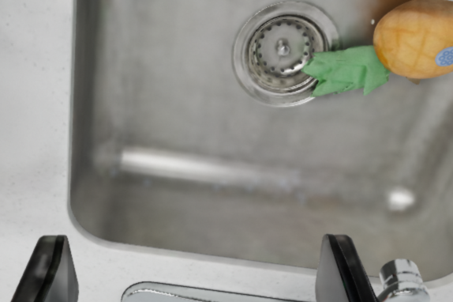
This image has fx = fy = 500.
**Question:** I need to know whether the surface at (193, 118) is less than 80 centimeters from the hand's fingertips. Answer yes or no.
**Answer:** Yes

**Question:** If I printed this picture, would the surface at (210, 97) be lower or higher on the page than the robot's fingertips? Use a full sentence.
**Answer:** The surface at (210, 97) is higher in the picture.

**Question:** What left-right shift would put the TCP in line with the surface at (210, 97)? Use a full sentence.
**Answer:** The lateral move that lines the hand up with the surface at (210, 97) is 0.9 centimeters right.

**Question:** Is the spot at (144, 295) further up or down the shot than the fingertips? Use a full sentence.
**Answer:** In the shot, the spot at (144, 295) appears further down.

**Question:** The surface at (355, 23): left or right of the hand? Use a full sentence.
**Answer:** The lateral correction needed for the surface at (355, 23) is to the right.

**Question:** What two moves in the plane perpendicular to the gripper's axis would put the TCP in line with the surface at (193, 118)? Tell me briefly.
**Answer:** Go 0.9 centimeters left and 17.1 centimeters down.

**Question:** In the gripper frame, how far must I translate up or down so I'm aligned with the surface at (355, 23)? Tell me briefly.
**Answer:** Move the gripper 6.1 centimeters down.

